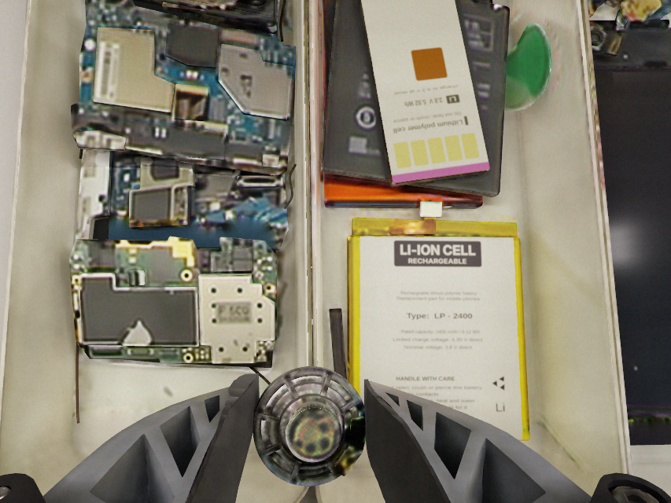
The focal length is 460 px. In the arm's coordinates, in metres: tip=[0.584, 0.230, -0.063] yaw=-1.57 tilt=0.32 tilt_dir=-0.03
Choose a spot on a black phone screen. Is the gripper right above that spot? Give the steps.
Black phone screen: at (660, 40)
Where the gripper would land: (309, 407)
Offset right in the picture ≈ 0.145 m
Offset up in the picture ≈ 0.134 m
Picture right, in the arm's axes = (cos(yaw), sin(yaw)) = (cos(-1.57), sin(-1.57)) = (0.001, -1.000)
Picture up, in the arm's axes = (-sin(yaw), cos(yaw)) = (1.000, 0.001)
Move = offset right × picture right + offset up × picture up = 0.145 × (0.001, -1.000) + 0.134 × (1.000, 0.001) = (0.134, -0.145) m
New position = tip + move = (0.584, 0.230) + (0.134, -0.145) = (0.718, 0.085) m
Distance to move = √(0.134² + (-0.145)²) = 0.197 m
Lined up (within 0.02 m)? 0.197 ≥ 0.02, so no
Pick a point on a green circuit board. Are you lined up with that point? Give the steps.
Green circuit board: at (153, 280)
Where the gripper would land: (309, 407)
Offset right in the picture ≈ -0.051 m
Offset up in the picture ≈ 0.038 m
Picture right, in the arm's axes = (cos(yaw), sin(yaw)) = (cos(-1.57), sin(-1.57)) = (0.001, -1.000)
Picture up, in the arm's axes = (-sin(yaw), cos(yaw)) = (1.000, 0.001)
Move = offset right × picture right + offset up × picture up = -0.051 × (0.001, -1.000) + 0.038 × (1.000, 0.001) = (0.038, 0.051) m
New position = tip + move = (0.584, 0.230) + (0.038, 0.051) = (0.622, 0.281) m
Distance to move = √(0.038² + 0.051²) = 0.064 m
Lined up (within 0.02 m)? 0.064 ≥ 0.02, so no
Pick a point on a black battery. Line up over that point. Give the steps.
Black battery: at (345, 101)
Where the gripper would land: (309, 407)
Offset right in the picture ≈ 0.015 m
Offset up in the picture ≈ 0.103 m
Picture right, in the arm's axes = (cos(yaw), sin(yaw)) = (cos(-1.57), sin(-1.57)) = (0.001, -1.000)
Picture up, in the arm's axes = (-sin(yaw), cos(yaw)) = (1.000, 0.001)
Move = offset right × picture right + offset up × picture up = 0.015 × (0.001, -1.000) + 0.103 × (1.000, 0.001) = (0.103, -0.015) m
New position = tip + move = (0.584, 0.230) + (0.103, -0.015) = (0.687, 0.215) m
Distance to move = √(0.103² + (-0.015)²) = 0.104 m
Lined up before moving (within 0.02 m)? 0.104 ≥ 0.02, so no
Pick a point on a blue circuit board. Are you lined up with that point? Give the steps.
Blue circuit board: at (176, 75)
Where the gripper would land: (309, 407)
Offset right in the picture ≈ -0.044 m
Offset up in the picture ≈ 0.109 m
Picture right, in the arm's axes = (cos(yaw), sin(yaw)) = (cos(-1.57), sin(-1.57)) = (0.001, -1.000)
Picture up, in the arm's axes = (-sin(yaw), cos(yaw)) = (1.000, 0.001)
Move = offset right × picture right + offset up × picture up = -0.044 × (0.001, -1.000) + 0.109 × (1.000, 0.001) = (0.109, 0.044) m
New position = tip + move = (0.584, 0.230) + (0.109, 0.044) = (0.693, 0.274) m
Distance to move = √(0.109² + 0.044²) = 0.118 m
Lined up (within 0.02 m)? 0.118 ≥ 0.02, so no
